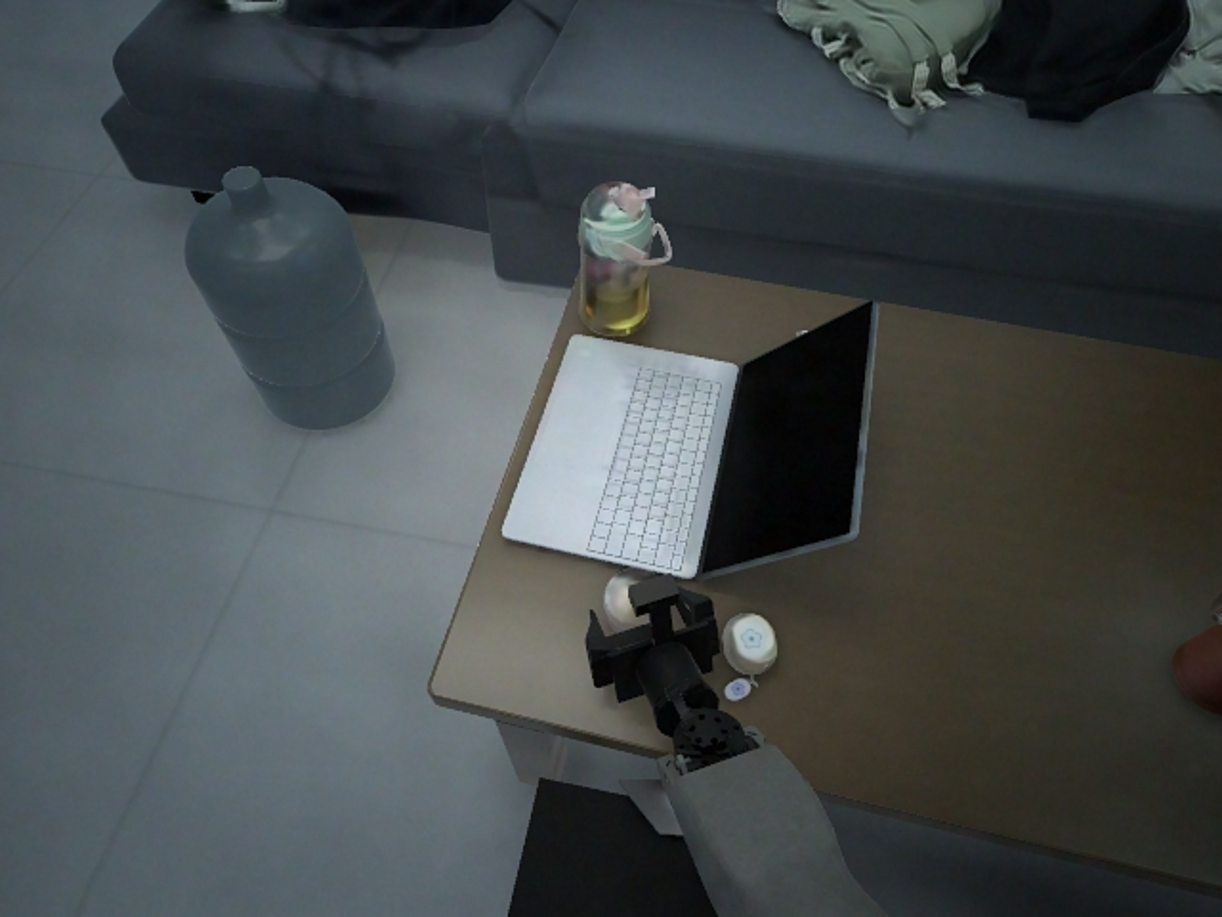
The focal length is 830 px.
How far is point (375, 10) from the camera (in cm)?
161.8
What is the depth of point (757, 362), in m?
1.088
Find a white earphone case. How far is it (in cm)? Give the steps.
Location: (755, 650)
Edge pixels: (748, 613), (750, 683)
Span in the image = √((750 - 748)² + (683 - 613)²) = 70 px
Actual span ≈ 7.4 cm
Depth = focal length · actual span / span in the image = 830 · 7.4 / 70 = 87.7 cm
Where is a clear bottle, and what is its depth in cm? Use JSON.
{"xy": [606, 272], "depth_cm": 106.7}
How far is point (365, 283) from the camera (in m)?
1.465
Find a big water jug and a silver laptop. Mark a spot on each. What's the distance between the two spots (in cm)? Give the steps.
Big water jug: pixel (285, 279), depth ≈ 129.5 cm
Silver laptop: pixel (709, 497), depth ≈ 100.4 cm
Difference in the image plane ≈ 70.6 cm
Depth difference = 129.5 - 100.4 = 29.1 cm
Total distance = √(difference in the image plane² + depth difference²) = √(70.6² + 29.1²) = 76.4 cm
